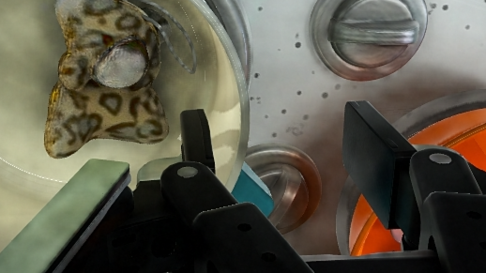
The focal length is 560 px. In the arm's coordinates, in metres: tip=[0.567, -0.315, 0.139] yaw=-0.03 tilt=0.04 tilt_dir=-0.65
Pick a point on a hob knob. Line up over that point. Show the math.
Hob knob: pixel (382, 22)
Spot straight below the gripper: (230, 54)
Error right in the picture ≈ 0.067 m
Error up in the picture ≈ 0.011 m
Picture right, in the arm's axes = (cos(yaw), sin(yaw)) = (cos(-0.03), sin(-0.03)) = (1.000, -0.030)
Picture up, in the arm's axes = (-sin(yaw), cos(yaw)) = (0.030, 1.000)
Move = error right · picture right + error up · picture up = 0.067 · (1.000, -0.030) + 0.011 · (0.030, 1.000) = (0.067, 0.009) m
Goal = tip + move = (0.567, -0.315) + (0.067, 0.009) = (0.634, -0.306) m
Distance to move = √(0.067² + 0.009²) = 0.068 m
Lined up before the move (within 0.02 m)? 0.068 ≥ 0.02, so no
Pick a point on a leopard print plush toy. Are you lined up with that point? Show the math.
Leopard print plush toy: pixel (128, 103)
Spot straight below the gripper: (230, 54)
Error right in the picture ≈ -0.045 m
Error up in the picture ≈ -0.008 m
Picture right, in the arm's axes = (cos(yaw), sin(yaw)) = (cos(-0.03), sin(-0.03)) = (1.000, -0.030)
Picture up, in the arm's axes = (-sin(yaw), cos(yaw)) = (0.030, 1.000)
Move = error right · picture right + error up · picture up = -0.045 · (1.000, -0.030) + (-0.008) · (0.030, 1.000) = (-0.045, -0.007) m
Goal = tip + move = (0.567, -0.315) + (-0.045, -0.007) = (0.522, -0.322) m
Distance to move = √((-0.045)² + (-0.007)²) = 0.046 m
Lined up (within 0.02 m)? 0.046 ≥ 0.02, so no
